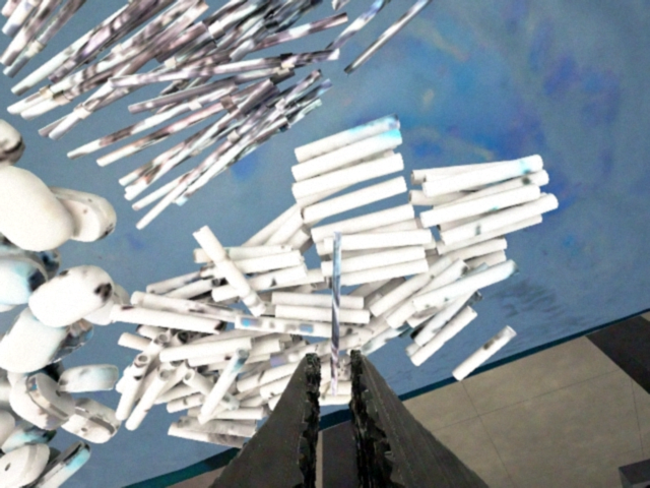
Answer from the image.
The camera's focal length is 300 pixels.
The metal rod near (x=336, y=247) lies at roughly 11.5 cm from the camera.
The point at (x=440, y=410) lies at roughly 131.7 cm from the camera.
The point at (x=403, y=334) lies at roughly 15.9 cm from the camera.
